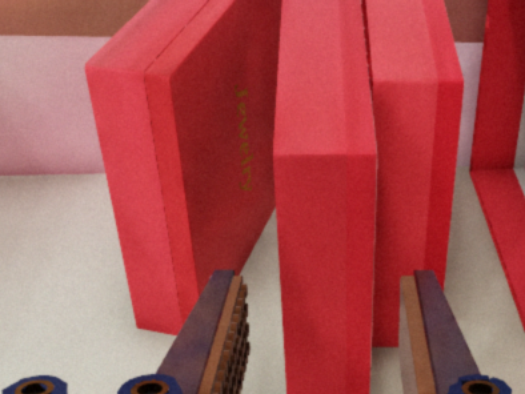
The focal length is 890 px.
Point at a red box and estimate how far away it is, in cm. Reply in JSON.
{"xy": [329, 63], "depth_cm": 21.9}
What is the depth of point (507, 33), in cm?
30.7
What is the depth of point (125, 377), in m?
0.259
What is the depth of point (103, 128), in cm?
22.9
